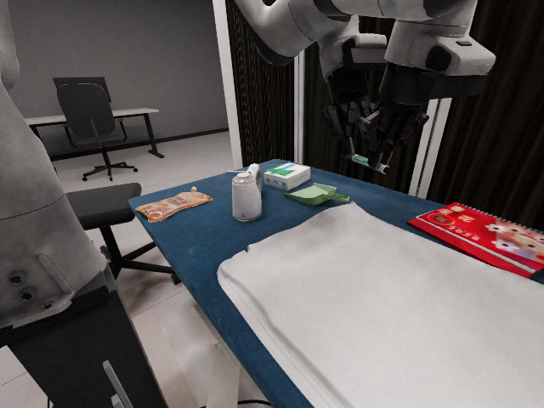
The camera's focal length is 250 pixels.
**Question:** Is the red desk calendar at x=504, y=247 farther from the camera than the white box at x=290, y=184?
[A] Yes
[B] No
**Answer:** B

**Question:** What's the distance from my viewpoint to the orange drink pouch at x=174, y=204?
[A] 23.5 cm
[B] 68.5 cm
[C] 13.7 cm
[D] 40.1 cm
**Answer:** B

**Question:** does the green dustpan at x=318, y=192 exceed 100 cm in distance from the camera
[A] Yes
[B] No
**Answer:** B

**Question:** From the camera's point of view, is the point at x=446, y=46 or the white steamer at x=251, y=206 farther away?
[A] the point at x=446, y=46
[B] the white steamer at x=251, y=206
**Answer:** B

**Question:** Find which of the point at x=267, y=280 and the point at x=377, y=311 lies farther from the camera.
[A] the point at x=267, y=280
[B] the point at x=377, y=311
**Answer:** A

